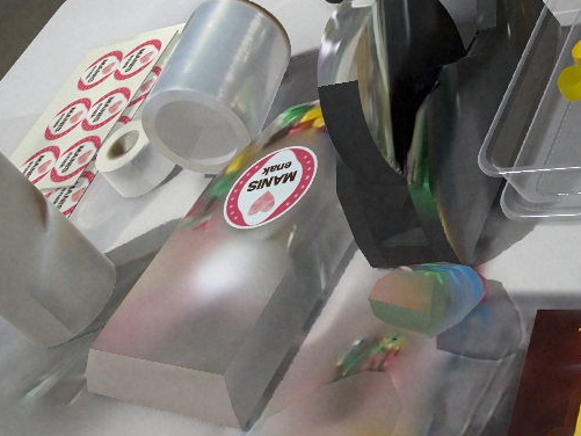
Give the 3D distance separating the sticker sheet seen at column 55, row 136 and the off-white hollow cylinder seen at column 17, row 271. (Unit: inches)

11.3

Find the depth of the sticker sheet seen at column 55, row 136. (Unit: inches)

34.6

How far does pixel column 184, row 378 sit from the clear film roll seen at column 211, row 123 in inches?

9.4

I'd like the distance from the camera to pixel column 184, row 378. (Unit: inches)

20.6

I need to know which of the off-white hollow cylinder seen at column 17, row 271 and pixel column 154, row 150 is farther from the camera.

pixel column 154, row 150

